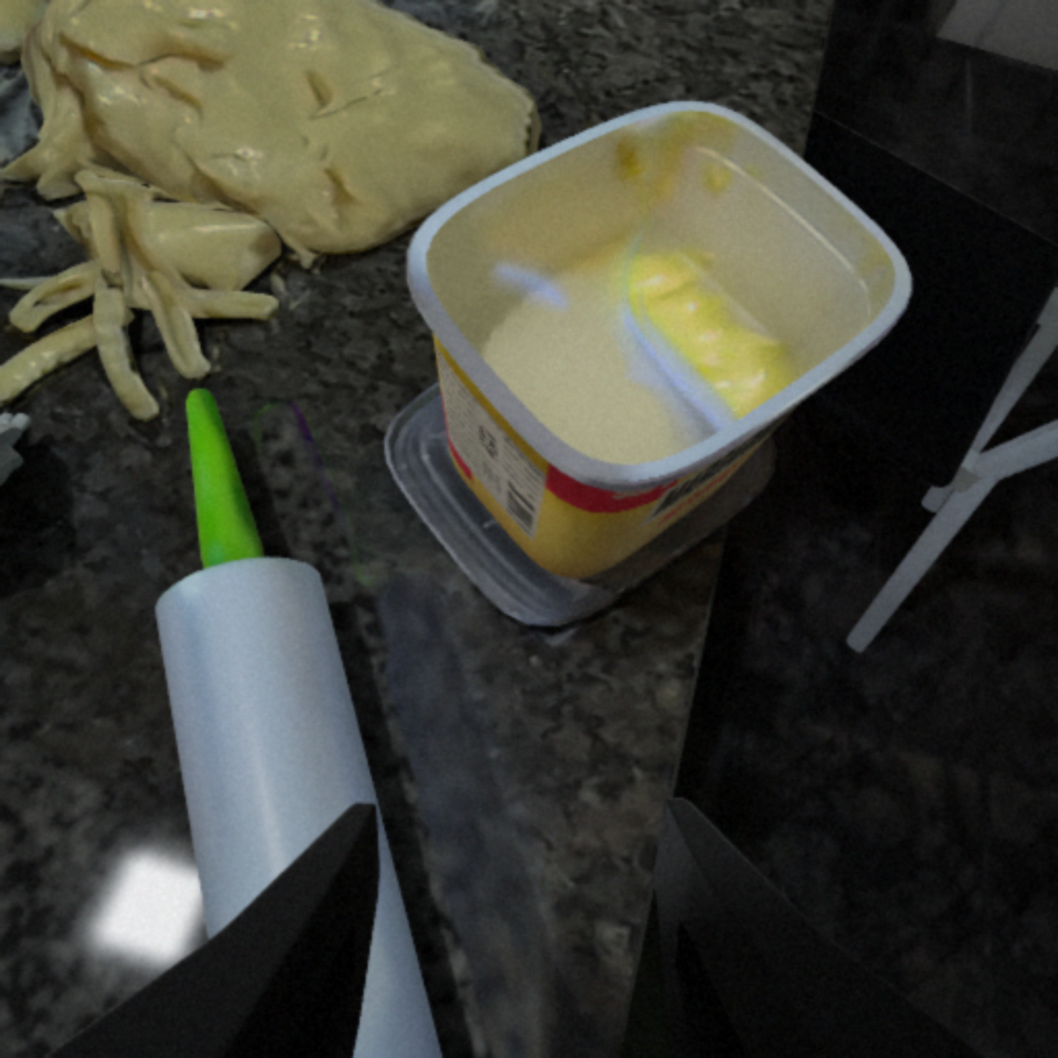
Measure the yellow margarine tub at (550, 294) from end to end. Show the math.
Actual span ≈ 14.5 cm
Opposite edges: (450, 456), (802, 159)
Span in pixels = √((802 - 450)² + (456 - 159)²) = 461 px
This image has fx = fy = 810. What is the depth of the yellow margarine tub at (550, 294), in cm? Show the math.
Depth = focal length · actual span / span in pixels = 810 · 14.5 / 461 = 25.5 cm
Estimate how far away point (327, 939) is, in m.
0.082
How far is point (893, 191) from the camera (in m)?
0.882
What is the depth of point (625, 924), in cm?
23.9
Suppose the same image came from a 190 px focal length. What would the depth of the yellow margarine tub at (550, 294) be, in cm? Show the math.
Depth = focal length · actual span / span in pixels = 190 · 14.5 / 461 = 6.0 cm
